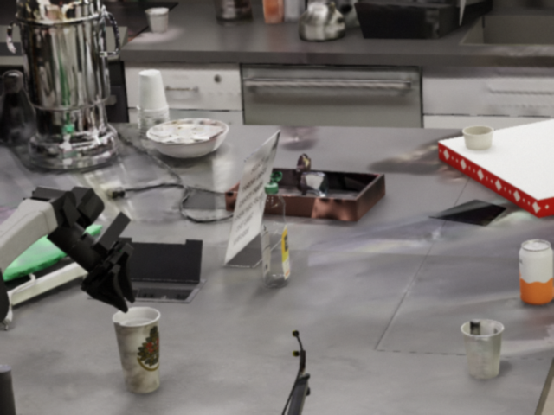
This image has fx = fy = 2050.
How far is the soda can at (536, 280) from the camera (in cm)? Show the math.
True span ≈ 13.4 cm
Edges: (535, 239), (537, 305)
Span in pixels = sqrt((537 - 535)^2 + (305 - 239)^2) = 66 px
Depth = focal length * true span / span in pixels = 2050 * 13.4 / 66 = 416.2 cm
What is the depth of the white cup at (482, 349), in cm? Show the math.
True span ≈ 6.7 cm
Edges: (465, 349), (501, 349)
Span in pixels = 501 - 465 = 36 px
Depth = focal length * true span / span in pixels = 2050 * 6.7 / 36 = 381.5 cm
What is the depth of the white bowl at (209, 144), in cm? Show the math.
True span ≈ 19.3 cm
Edges: (148, 138), (224, 138)
Span in pixels = 224 - 148 = 76 px
Depth = focal length * true span / span in pixels = 2050 * 19.3 / 76 = 520.6 cm
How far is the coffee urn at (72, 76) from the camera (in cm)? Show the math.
True span ≈ 37.5 cm
Edges: (67, 22), (81, 167)
Span in pixels = sqrt((81 - 67)^2 + (167 - 22)^2) = 146 px
Depth = focal length * true span / span in pixels = 2050 * 37.5 / 146 = 526.5 cm
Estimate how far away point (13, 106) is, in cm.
540.5
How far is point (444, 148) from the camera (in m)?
5.05
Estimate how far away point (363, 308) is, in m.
4.21
